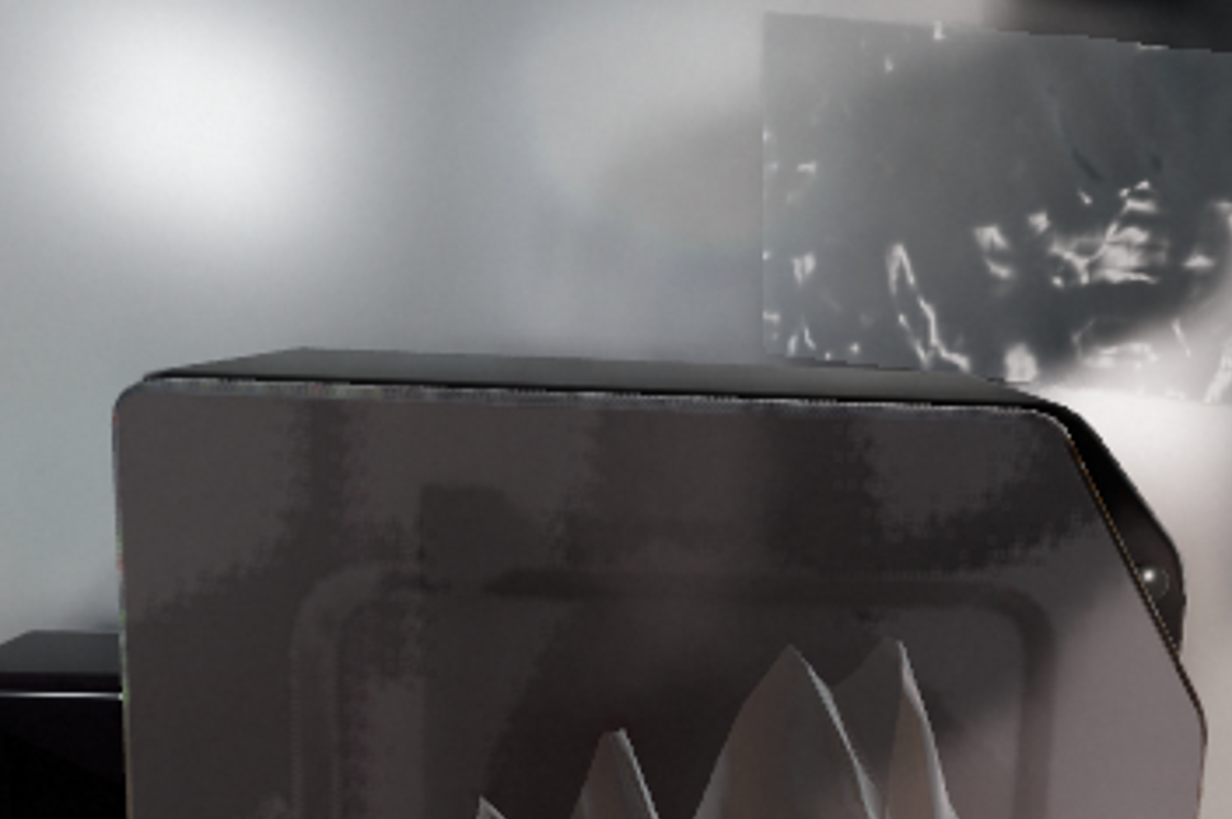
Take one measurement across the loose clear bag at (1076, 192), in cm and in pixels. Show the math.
Actual size: about 13.5 cm
Endpoints: (1058, 384), (1092, 38)
Apparent size = sqrt((1092 - 1058)^2 + (384 - 38)^2) = 348 px
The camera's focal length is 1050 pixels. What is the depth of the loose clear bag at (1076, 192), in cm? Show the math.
Distance from the camera = focal length * actual size / apparent size = 1050 * 13.5 / 348 = 40.7 cm
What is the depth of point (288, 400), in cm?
26.6
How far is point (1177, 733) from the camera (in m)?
0.29
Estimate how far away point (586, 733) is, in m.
0.28
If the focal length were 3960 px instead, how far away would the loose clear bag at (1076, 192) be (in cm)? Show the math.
Distance from the camera = focal length * actual size / apparent size = 3960 * 13.5 / 348 = 153.6 cm
